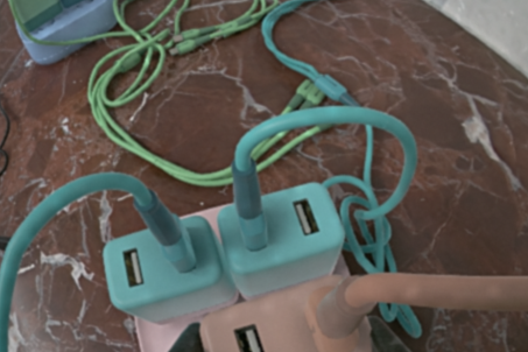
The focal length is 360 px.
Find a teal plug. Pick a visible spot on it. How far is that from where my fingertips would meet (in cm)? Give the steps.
Where the fingertips would meet: pixel (284, 339), depth ≈ 9.3 cm
Teal plug: pixel (251, 241), depth ≈ 10.3 cm
Forward = object depth - fingertip depth = 10.3 - 9.3 = 1.0 cm
Right of the fingertips ≈ -1.0 cm
Down from the fingertips ≈ -2.6 cm
Distance = √(forward² + right² + down²) = √(1.0² + (-1.0)² + (-2.6)²) = 3.0 cm
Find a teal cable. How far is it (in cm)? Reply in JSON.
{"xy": [34, 227], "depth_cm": 5.3}
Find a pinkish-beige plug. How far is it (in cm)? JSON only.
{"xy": [330, 344], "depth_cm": 6.2}
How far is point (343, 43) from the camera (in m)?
0.280
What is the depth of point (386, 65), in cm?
26.6
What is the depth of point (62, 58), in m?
0.285
